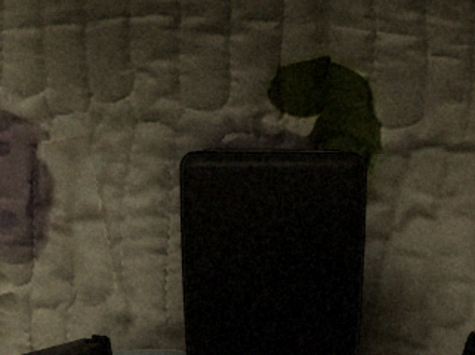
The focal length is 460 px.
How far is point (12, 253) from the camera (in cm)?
13.8
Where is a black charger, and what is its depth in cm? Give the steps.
Pixel: (298, 280)
Opposite edges: (182, 281), (363, 281)
Size in pixels = 363 - 182 = 181 px
Physical size ≈ 4.3 cm
Depth = focal length · physical size / size in pixels = 460 · 4.3 / 181 = 10.9 cm
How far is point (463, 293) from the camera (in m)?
0.14
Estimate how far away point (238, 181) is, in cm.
10.3
